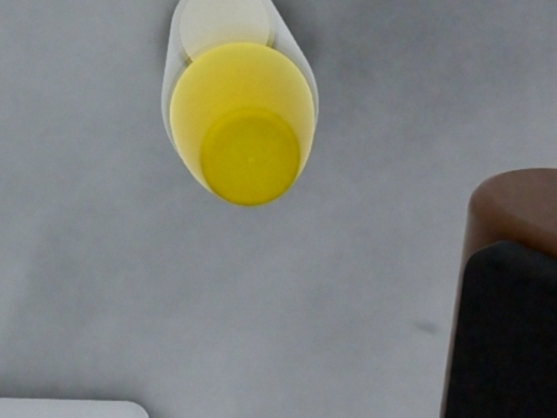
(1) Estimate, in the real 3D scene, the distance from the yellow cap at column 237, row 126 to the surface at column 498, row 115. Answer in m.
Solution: 0.156 m
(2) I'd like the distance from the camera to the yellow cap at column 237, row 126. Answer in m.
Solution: 0.139 m
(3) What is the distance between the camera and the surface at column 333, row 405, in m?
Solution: 0.302 m
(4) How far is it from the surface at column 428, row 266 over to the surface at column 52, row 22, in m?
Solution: 0.111 m
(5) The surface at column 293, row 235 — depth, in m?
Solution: 0.288 m
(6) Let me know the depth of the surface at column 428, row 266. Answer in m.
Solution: 0.293 m
